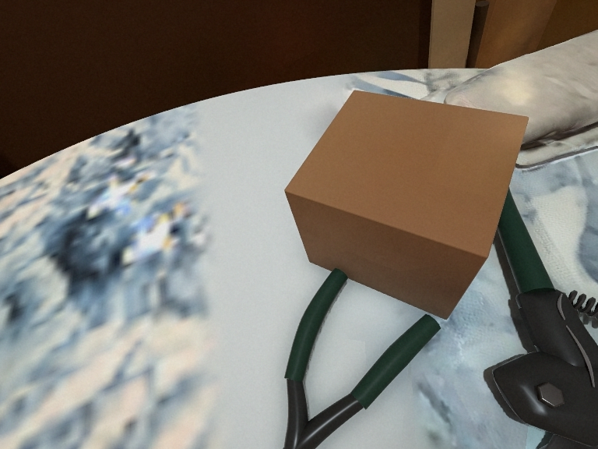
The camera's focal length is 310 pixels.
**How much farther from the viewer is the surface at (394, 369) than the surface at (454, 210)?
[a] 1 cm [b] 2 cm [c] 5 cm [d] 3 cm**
d

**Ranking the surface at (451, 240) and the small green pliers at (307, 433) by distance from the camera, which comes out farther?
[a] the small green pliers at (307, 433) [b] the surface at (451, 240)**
a

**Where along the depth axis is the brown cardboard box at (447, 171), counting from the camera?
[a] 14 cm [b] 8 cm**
a

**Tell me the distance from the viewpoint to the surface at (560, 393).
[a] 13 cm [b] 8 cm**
a

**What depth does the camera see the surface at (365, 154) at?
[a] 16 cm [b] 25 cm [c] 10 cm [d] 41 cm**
a

